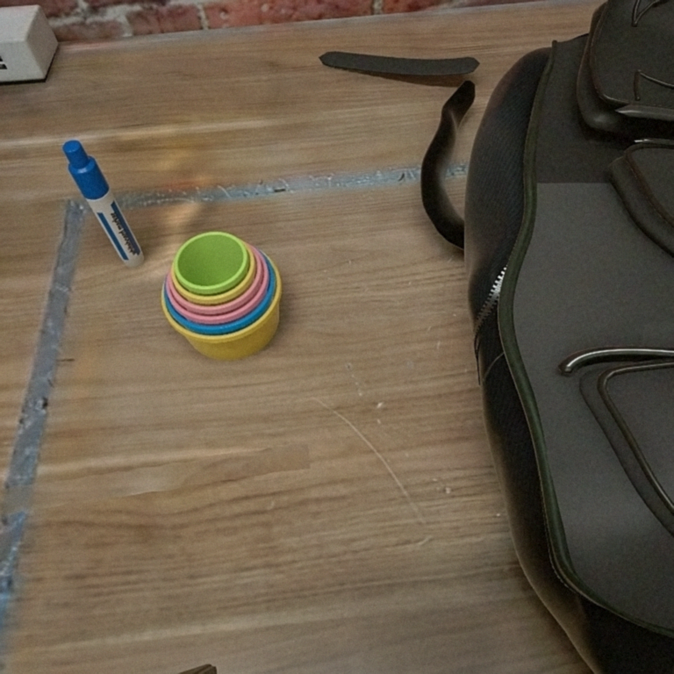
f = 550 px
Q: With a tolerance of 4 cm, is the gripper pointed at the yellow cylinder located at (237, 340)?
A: no
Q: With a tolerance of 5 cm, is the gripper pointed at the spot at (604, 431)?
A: no
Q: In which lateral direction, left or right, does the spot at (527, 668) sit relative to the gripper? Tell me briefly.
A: Right, I think.
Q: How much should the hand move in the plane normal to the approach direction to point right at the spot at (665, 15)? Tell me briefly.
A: 18.7 cm right and 21.8 cm up, roughly.
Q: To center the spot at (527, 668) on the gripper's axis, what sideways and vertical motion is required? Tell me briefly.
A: The gripper should go 9.3 cm right and 13.7 cm down.
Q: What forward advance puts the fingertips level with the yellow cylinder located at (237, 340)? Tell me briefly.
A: Roughly 25.0 cm ahead of the tips.
